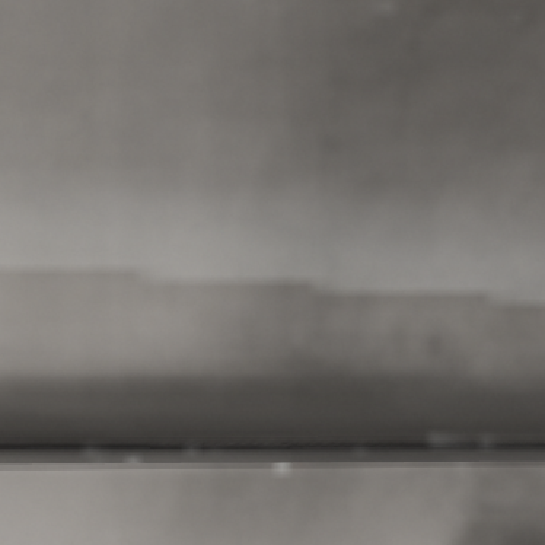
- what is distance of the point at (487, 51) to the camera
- 135 mm
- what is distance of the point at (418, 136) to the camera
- 133 mm
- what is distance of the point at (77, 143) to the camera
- 128 mm
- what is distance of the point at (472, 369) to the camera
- 132 mm
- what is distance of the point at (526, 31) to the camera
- 136 mm
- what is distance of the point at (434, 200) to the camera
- 133 mm
